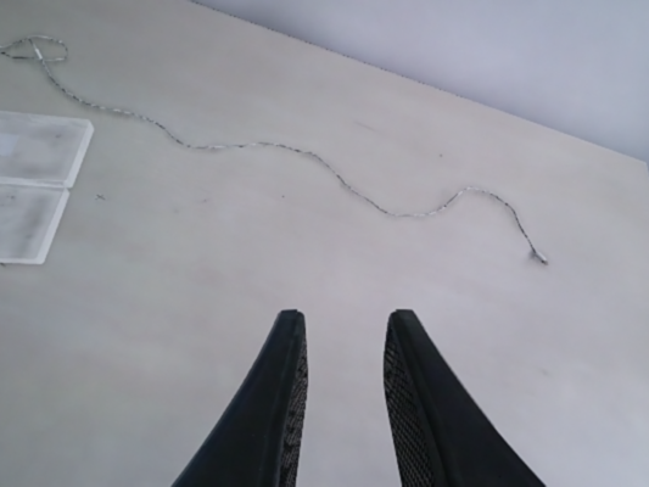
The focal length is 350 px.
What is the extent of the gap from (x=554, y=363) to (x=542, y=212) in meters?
0.208

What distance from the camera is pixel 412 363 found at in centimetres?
6.9

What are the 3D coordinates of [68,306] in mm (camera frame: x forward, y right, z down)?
(332, -239, 59)

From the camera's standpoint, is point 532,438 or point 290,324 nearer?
point 290,324

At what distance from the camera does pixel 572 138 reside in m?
0.565

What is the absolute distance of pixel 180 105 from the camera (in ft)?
1.527

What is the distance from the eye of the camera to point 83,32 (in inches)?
19.64

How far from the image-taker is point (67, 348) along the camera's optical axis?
1.036 feet

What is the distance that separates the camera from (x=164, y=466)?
28.7 cm

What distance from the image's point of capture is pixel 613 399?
1.216 ft

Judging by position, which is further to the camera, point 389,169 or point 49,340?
point 389,169

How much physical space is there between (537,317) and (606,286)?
0.399ft

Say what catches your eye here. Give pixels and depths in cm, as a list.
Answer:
- white rectangular case (14,154): 39.3 cm

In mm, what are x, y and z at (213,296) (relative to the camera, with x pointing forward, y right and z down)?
(357, -112, 54)

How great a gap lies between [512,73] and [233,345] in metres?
0.538

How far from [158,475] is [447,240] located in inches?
14.77

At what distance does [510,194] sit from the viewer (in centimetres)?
48.6

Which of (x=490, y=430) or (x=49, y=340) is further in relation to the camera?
(x=49, y=340)
